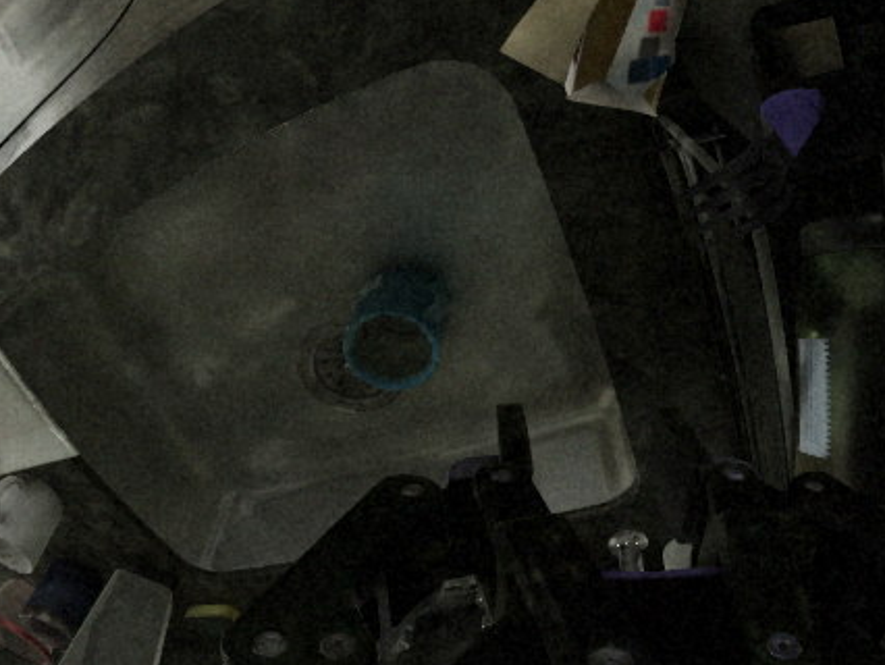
The lateral correction needed for the spot at pixel <165, 98> is to the left.
The lateral move that lines the hand up with the spot at pixel <422, 225> is 84 millimeters to the left.
Depth-wise, along the approach, the spot at pixel <422, 225> lies in front of the fingers by 382 millimeters.
In the wrist camera image, the vertical offset of the spot at pixel <165, 98> from the gripper's pointing line is 126 millimeters up.
The forward distance from the fingertips along the gripper's pointing direction to the spot at pixel <165, 98> is 200 millimeters.
